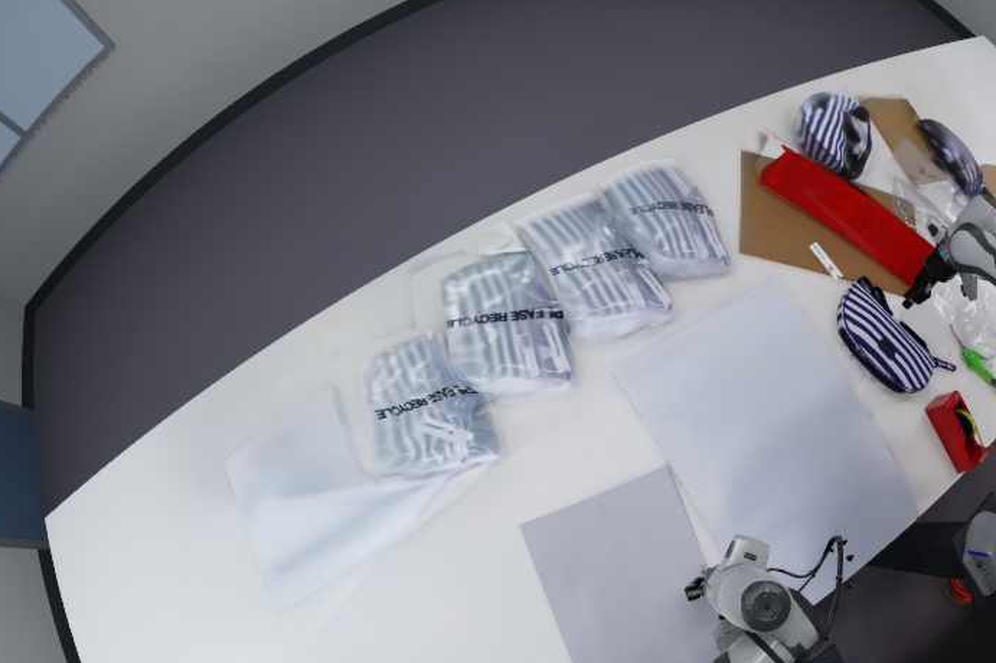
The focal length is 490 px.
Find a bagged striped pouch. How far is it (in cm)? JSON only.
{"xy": [519, 352], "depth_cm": 101.3}
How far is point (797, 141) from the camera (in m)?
1.110
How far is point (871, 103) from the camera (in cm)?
112.3
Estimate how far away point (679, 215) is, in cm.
103.3
